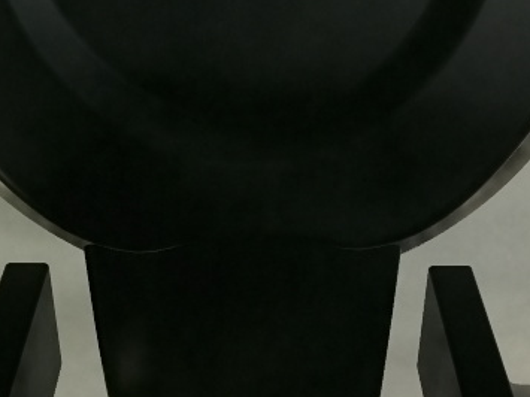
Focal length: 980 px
- If I wanted my jaws lined up with the spot at pixel (515, 242), how far would I slide sideways? Use a full sentence.
- The off-center distance of the spot at pixel (515, 242) from the gripper centerline is 10.7 centimetres to the right.
- Would the gripper still be short of the spot at pixel (515, 242) after advancing 10 centimetres in the direction it points? Return a boolean.
- true
